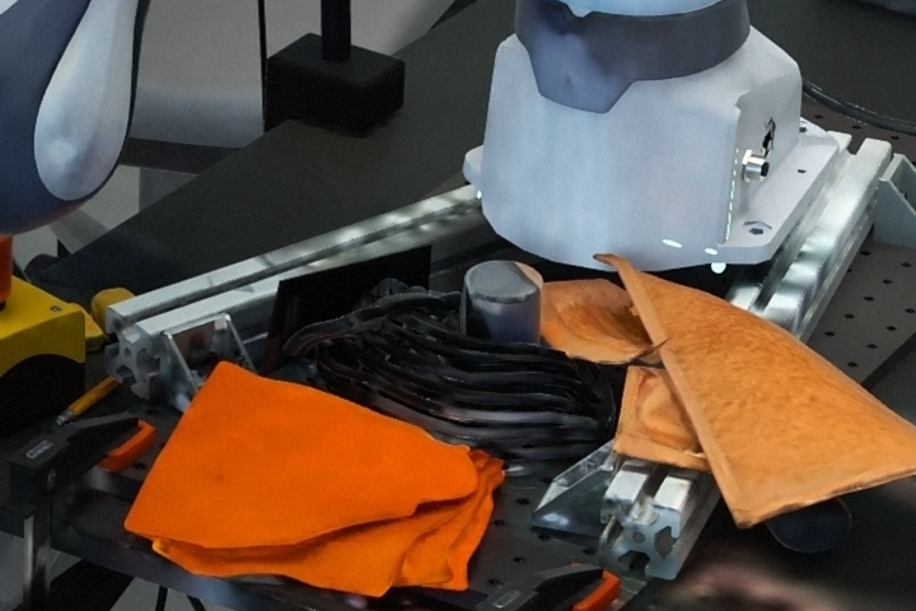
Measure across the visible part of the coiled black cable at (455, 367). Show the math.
True size ≈ 15.2 cm
Endpoints: (335, 319), (611, 431)
Size in pixels = √((611 − 335)² + (431 − 319)²) = 298 px
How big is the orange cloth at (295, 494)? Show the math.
True size ≈ 16.9 cm
Endpoints: (162, 450), (471, 553)
Size in pixels = √((471 − 162)² + (553 − 450)²) = 326 px
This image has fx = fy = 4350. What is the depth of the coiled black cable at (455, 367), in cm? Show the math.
Distance from the camera = focal length × true size ÷ size in pixels = 4350 × 15.2 ÷ 298 = 221.9 cm
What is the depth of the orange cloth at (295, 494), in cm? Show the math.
Distance from the camera = focal length × true size ÷ size in pixels = 4350 × 16.9 ÷ 326 = 225.5 cm
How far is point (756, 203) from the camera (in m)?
2.353
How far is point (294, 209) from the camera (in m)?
2.483
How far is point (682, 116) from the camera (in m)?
2.271
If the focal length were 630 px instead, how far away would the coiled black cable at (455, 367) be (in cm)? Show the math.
Distance from the camera = focal length × true size ÷ size in pixels = 630 × 15.2 ÷ 298 = 32.1 cm
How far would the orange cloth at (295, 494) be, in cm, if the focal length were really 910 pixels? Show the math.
Distance from the camera = focal length × true size ÷ size in pixels = 910 × 16.9 ÷ 326 = 47.2 cm
